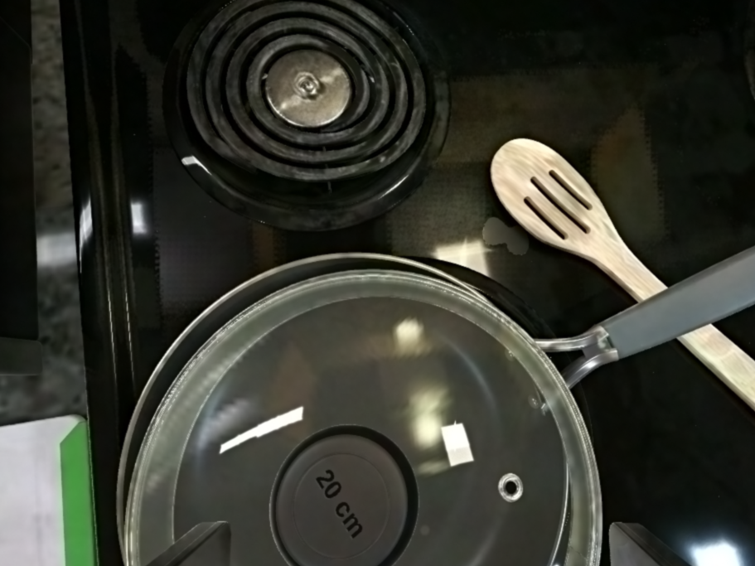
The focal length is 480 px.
Is the fingertip distance to the pan seen at 635,329 shorter than 10 inches? Answer: yes
I'm aiming for the stove burner coil seen at 302,98: left or right from here? Answer in a sentence. Answer: I'm going with left.
camera image wise should i go up or down to be aiming at the wooden spatula seen at 600,248
Answer in a sentence. Answer: Shift up.
From the wrist camera, does the wooden spatula seen at 600,248 show up left or right of the gripper? Tell me briefly. Answer: From what I can see, right.
